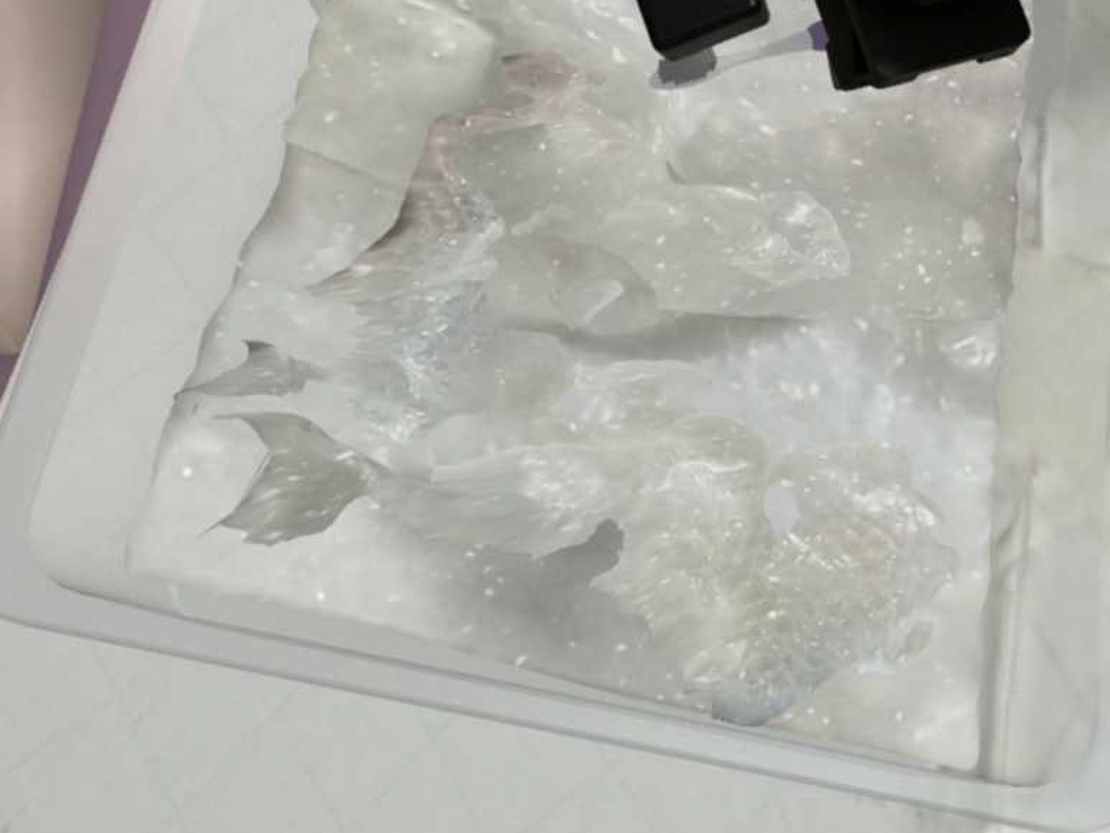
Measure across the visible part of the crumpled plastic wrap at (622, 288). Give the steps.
Actual size ≈ 30.2 cm
Edges: (270, 201), (999, 381)
Size in the image = √((999 - 270)² + (381 - 201)²) = 751 px
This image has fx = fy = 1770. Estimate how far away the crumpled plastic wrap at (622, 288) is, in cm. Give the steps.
Depth = focal length × actual size / size in the image = 1770 × 30.2 / 751 = 71.2 cm
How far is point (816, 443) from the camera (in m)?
0.69
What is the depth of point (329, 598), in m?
0.62
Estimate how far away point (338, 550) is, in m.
0.63
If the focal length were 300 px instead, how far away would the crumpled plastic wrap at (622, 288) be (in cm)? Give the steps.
Depth = focal length × actual size / size in the image = 300 × 30.2 / 751 = 12.1 cm
